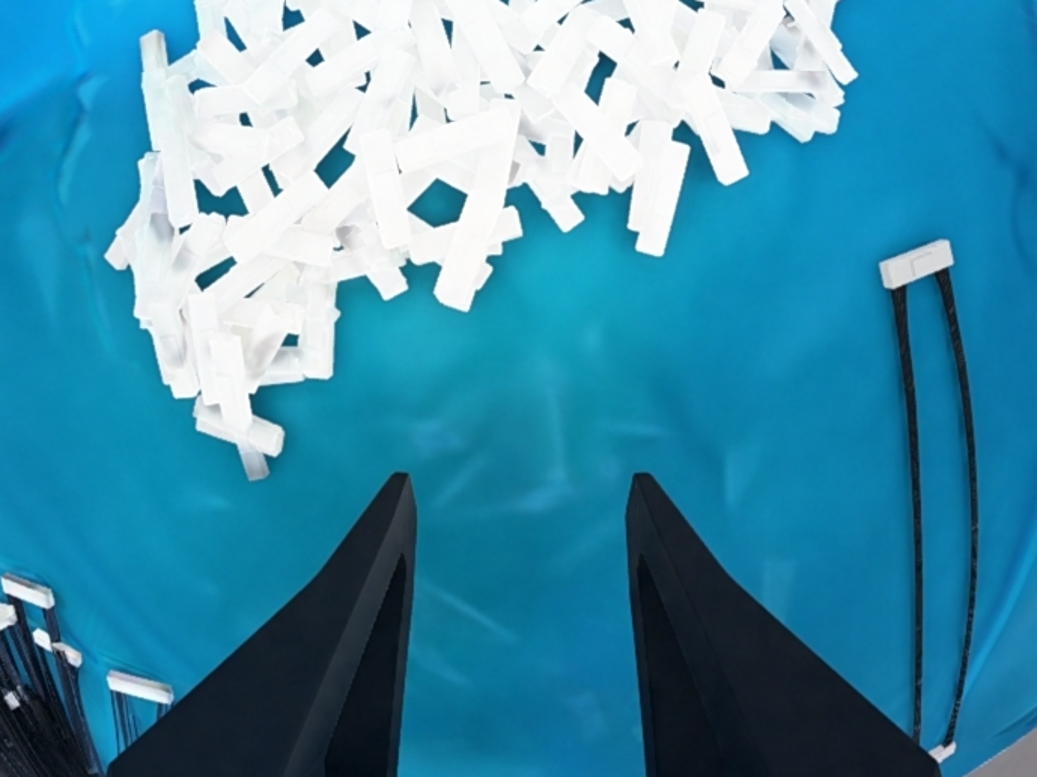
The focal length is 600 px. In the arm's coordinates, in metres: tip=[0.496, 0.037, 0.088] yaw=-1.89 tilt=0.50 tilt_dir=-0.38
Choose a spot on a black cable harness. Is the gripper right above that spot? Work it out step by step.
Black cable harness: pixel (964, 381)
Spot straight below the gripper: (513, 410)
Offset right in the picture ≈ 0.162 m
Offset up in the picture ≈ 0.005 m
Picture right, in the arm's axes = (cos(yaw), sin(yaw)) = (cos(-1.89), sin(-1.89)) = (-0.314, -0.949)
Picture up, in the arm's axes = (-sin(yaw), cos(yaw)) = (0.949, -0.314)
Move = offset right × picture right + offset up × picture up = 0.162 × (-0.314, -0.949) + 0.005 × (0.949, -0.314) = (-0.046, -0.155) m
Goal = tip + move = (0.496, 0.037) + (-0.046, -0.155) = (0.450, -0.118) m
Length of the move = √((-0.046)² + (-0.155)²) = 0.162 m
Lined up (within 0.02 m)? 0.162 ≥ 0.02, so no
